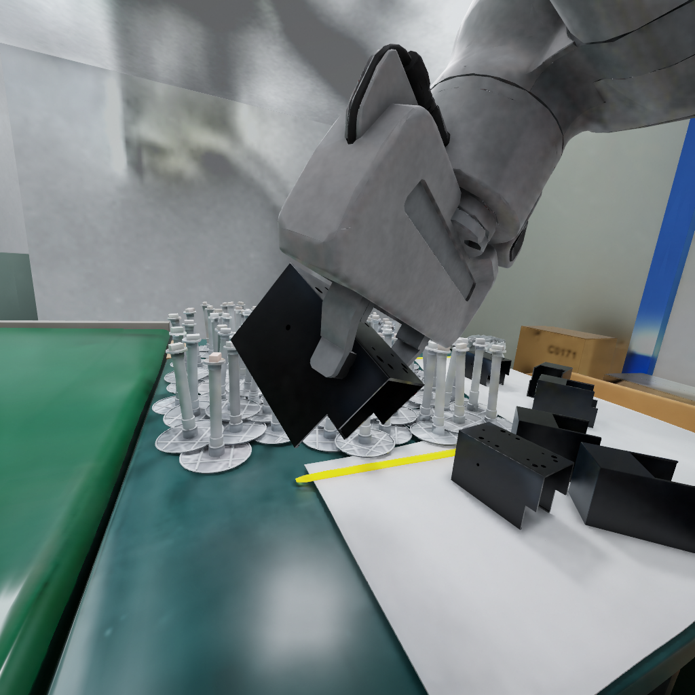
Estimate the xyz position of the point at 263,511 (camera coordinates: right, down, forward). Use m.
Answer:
(-0.096, 0.186, 0.363)

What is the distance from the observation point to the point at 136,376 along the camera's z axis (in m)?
0.696

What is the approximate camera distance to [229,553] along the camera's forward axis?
0.306 meters

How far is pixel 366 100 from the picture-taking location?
0.113 meters

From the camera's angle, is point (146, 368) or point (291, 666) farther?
point (146, 368)

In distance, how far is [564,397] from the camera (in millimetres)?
656

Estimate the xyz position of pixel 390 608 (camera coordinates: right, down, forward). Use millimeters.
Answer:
(35, 210, 258)

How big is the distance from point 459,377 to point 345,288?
46.9 centimetres

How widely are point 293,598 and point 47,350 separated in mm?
938

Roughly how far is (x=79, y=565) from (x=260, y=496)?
0.550 feet

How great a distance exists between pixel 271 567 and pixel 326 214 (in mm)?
314

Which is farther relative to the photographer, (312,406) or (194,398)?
(194,398)

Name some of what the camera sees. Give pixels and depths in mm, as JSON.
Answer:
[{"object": "black cover", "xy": [644, 491], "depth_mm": 339}, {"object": "grey stand", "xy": [170, 442], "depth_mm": 478}]

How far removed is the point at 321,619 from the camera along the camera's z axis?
0.254 m

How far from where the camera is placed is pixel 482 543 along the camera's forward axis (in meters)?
0.330

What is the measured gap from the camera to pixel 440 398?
21.60 inches

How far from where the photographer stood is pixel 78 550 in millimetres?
285

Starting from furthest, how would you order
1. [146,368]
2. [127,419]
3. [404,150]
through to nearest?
[146,368] > [127,419] > [404,150]
